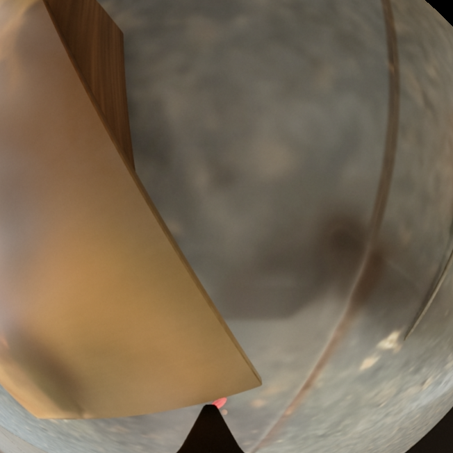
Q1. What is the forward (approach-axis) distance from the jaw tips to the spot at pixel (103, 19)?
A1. approx. 1.1 centimeters

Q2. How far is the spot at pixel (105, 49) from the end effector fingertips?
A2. approx. 17.7 centimeters

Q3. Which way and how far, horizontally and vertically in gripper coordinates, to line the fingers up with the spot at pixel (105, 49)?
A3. 5.3 centimeters left, 16.8 centimeters up

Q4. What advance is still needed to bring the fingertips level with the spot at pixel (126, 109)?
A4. approx. 5.1 centimeters

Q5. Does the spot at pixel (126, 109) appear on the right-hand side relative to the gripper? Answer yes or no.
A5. no

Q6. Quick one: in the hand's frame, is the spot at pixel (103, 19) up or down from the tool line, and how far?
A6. 18.8 centimeters up

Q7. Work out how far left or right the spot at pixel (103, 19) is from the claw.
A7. 5.6 centimeters left

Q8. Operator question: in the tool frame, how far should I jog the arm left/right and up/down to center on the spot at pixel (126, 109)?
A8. 4.9 centimeters left, 14.4 centimeters up

